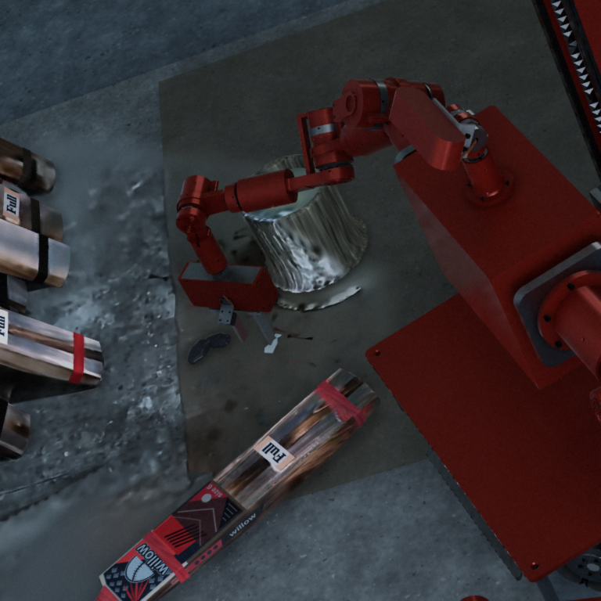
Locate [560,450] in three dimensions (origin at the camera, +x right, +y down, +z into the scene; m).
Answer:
(0.373, 0.215, 2.836)

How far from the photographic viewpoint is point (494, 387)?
9.732ft

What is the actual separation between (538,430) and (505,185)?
41.9 centimetres

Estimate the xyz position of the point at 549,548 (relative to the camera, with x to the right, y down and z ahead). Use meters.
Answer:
(0.343, 0.342, 2.724)

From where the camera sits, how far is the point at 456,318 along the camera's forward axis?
3.095 meters

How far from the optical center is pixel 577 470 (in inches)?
110.20

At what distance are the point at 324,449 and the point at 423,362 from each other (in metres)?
0.345

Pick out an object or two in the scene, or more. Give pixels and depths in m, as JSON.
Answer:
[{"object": "leaning bat", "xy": [37, 252], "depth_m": 3.954}, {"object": "cricket bat", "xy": [306, 453], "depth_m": 3.317}]

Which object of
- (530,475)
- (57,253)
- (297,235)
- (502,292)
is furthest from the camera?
(57,253)

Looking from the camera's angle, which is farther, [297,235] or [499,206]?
[297,235]

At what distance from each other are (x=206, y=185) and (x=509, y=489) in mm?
882

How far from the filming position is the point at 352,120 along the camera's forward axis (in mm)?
2973

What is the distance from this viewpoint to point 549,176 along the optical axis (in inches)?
103.76

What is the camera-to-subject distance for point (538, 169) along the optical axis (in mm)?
2654

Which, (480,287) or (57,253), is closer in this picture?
(480,287)

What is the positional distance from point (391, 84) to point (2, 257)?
3.915 ft

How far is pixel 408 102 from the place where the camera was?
257.0 cm

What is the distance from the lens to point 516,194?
263.6 centimetres
